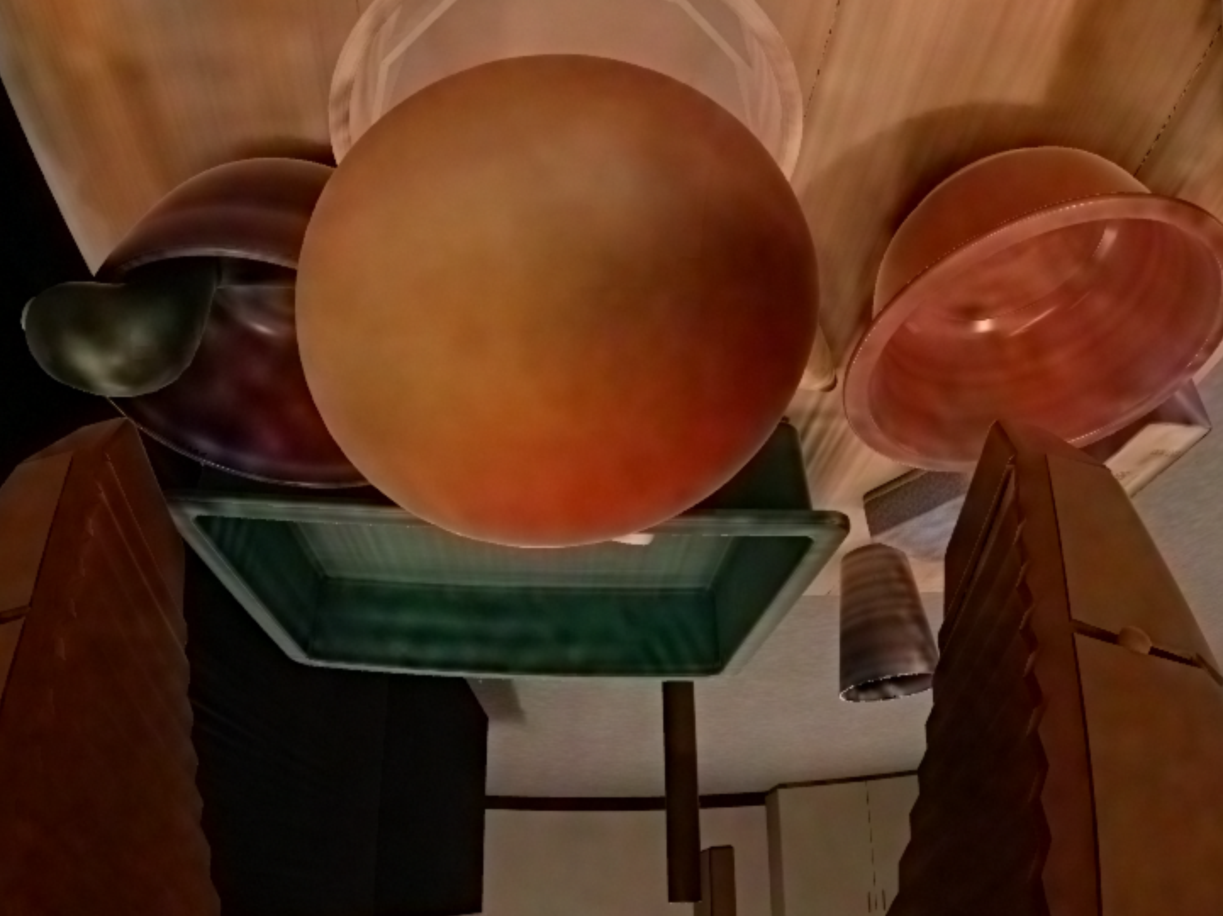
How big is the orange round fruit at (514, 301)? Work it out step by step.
Physical size ≈ 6.7 cm
Edges: (295, 301), (820, 301)
Apparent size = 820 - 295 = 525 px
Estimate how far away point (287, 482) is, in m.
0.323
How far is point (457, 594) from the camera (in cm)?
60.0
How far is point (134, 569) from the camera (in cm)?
8.0
